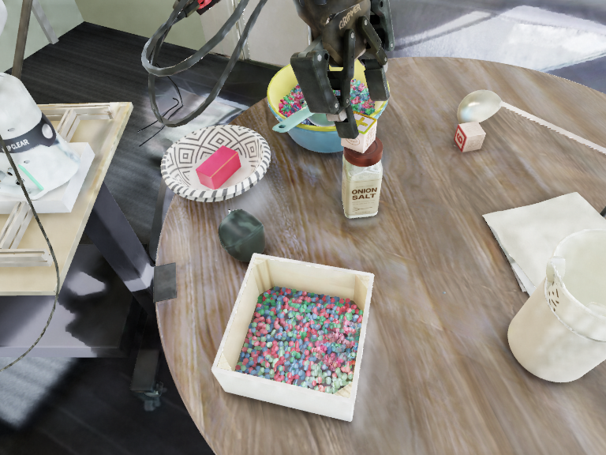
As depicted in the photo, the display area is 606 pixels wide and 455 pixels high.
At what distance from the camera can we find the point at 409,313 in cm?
47.7

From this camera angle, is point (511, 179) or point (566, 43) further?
point (566, 43)

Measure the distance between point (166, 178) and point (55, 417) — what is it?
4.180 feet

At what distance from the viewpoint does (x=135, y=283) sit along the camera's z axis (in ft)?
4.389

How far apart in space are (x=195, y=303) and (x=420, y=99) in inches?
19.12

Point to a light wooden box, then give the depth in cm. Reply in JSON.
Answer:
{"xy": [343, 404], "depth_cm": 36.9}

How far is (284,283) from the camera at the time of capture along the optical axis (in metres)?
0.492

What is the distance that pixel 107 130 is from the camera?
3.793 feet

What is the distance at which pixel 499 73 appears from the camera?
0.739 meters

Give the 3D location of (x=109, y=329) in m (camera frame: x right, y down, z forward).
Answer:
(-0.633, 0.331, 1.391)

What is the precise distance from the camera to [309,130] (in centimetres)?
57.3

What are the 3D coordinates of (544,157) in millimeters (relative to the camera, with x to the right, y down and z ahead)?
(345, -100, 611)

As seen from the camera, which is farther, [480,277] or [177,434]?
[177,434]

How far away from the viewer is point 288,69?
2.156ft

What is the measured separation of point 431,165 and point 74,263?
140.0 cm

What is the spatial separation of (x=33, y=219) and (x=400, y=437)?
94.2cm

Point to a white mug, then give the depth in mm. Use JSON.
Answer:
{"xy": [559, 351], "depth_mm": 374}

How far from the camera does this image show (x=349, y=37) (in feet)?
1.252
